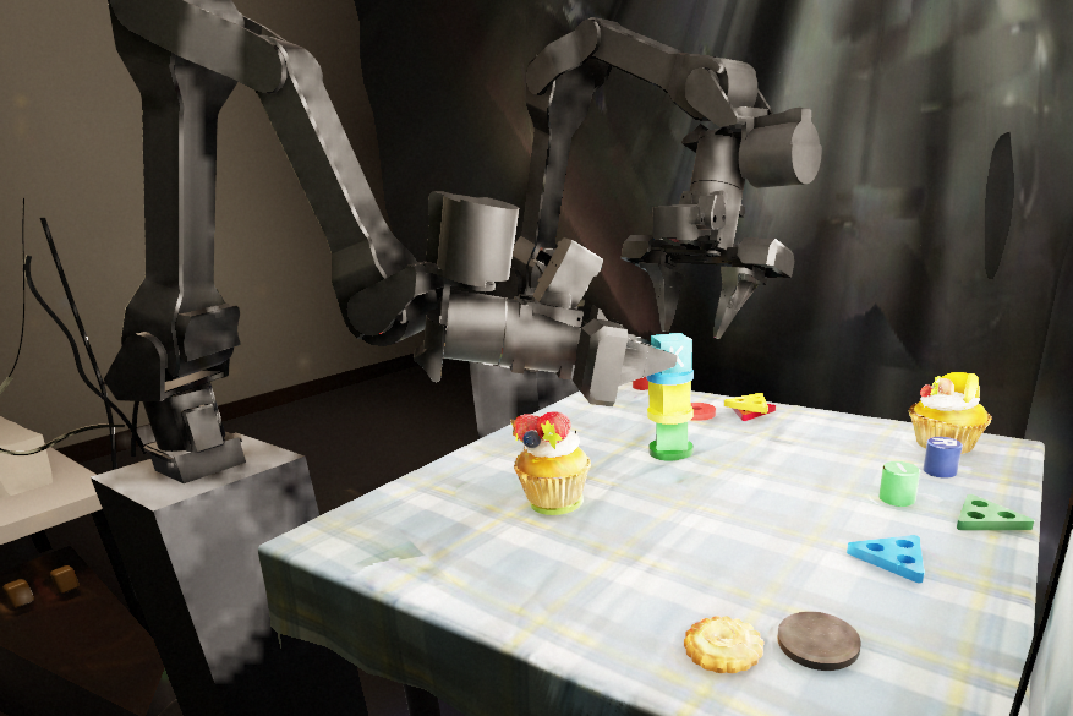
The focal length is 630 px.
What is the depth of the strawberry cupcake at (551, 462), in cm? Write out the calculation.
Real size ≈ 7.7 cm
Opposite edges: (548, 412), (555, 507)
Apparent size = √((555 − 548)² + (507 − 412)²) = 95 px
Depth = focal length × real size ÷ apparent size = 630 × 7.7 ÷ 95 = 51.1 cm
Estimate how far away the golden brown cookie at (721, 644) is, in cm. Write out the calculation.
Real size ≈ 4.4 cm
Opposite edges: (684, 644), (763, 644)
Apparent size = 763 − 684 = 79 px
Depth = focal length × real size ÷ apparent size = 630 × 4.4 ÷ 79 = 35.1 cm
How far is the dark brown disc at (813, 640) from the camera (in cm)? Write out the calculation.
Real size ≈ 4.5 cm
Opposite edges: (777, 635), (861, 647)
Apparent size = √((861 − 777)² + (647 − 635)²) = 85 px
Depth = focal length × real size ÷ apparent size = 630 × 4.5 ÷ 85 = 33.4 cm
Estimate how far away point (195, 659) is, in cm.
63.2
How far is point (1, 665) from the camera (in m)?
1.239
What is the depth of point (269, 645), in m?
0.663
